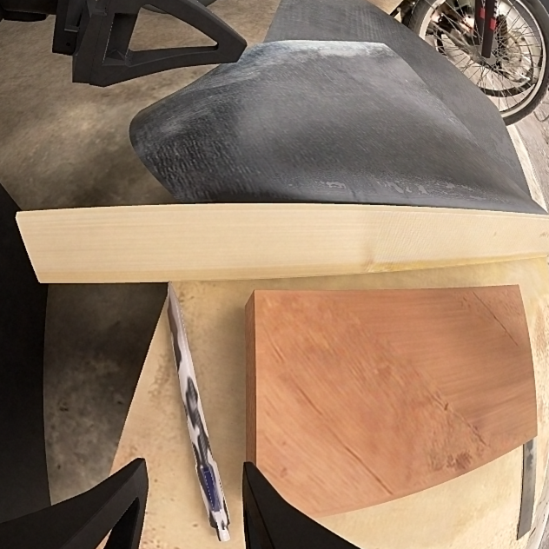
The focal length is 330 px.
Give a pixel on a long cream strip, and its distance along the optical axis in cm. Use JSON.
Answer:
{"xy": [245, 248], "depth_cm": 16.5}

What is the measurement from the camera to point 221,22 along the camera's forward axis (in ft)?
0.41

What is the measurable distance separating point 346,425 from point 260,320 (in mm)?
62

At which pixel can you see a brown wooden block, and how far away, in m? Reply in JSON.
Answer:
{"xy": [331, 396], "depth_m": 0.138}

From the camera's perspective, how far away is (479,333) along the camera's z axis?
16.8 cm

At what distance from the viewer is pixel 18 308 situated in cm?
32.8

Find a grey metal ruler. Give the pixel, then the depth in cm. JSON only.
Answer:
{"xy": [529, 445], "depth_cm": 18.4}

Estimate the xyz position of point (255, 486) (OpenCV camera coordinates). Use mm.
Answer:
(-3, 59, 78)

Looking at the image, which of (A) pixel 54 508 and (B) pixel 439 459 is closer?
(A) pixel 54 508

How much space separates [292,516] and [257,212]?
0.13 metres

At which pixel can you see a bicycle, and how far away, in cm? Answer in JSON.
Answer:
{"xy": [486, 27], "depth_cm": 57.3}

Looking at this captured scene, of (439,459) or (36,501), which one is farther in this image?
(36,501)

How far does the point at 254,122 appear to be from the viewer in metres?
0.20

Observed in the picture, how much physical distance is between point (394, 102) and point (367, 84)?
0.105ft

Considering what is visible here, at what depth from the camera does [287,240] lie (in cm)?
16.7

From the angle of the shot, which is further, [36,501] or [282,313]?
[36,501]

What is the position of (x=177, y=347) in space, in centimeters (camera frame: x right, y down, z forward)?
(-4.7, 3.7, 15.2)

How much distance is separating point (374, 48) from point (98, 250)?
380 mm

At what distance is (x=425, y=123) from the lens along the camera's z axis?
0.862ft

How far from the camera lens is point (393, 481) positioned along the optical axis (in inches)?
5.09

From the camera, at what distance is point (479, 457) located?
142mm
